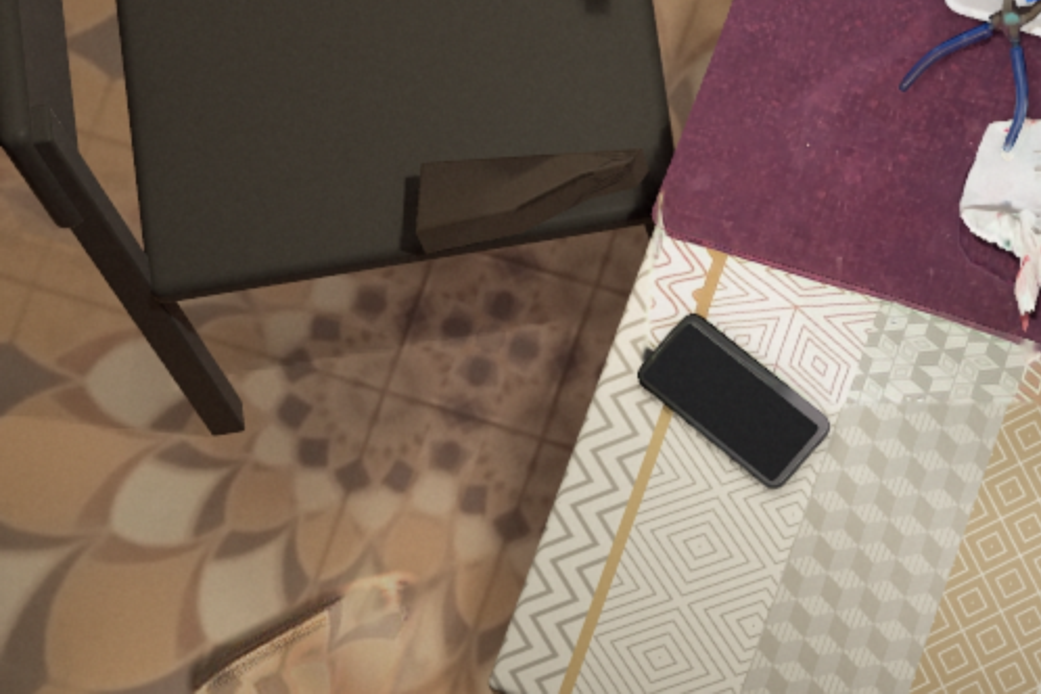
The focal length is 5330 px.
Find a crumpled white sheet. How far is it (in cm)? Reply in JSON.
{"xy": [1002, 180], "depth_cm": 450.8}
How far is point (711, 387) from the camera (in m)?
4.474
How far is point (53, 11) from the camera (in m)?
4.708
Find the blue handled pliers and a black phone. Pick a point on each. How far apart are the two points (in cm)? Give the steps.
Blue handled pliers: pixel (1010, 21), depth ≈ 451.9 cm
Black phone: pixel (734, 400), depth ≈ 446.8 cm
Offset across the image ≈ 39.6 cm
Depth offset = 451.9 - 446.8 = 5.1 cm
Distance = √(offset across the image² + depth offset²) = √(39.6² + 5.1²) = 39.9 cm
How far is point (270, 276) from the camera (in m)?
4.911
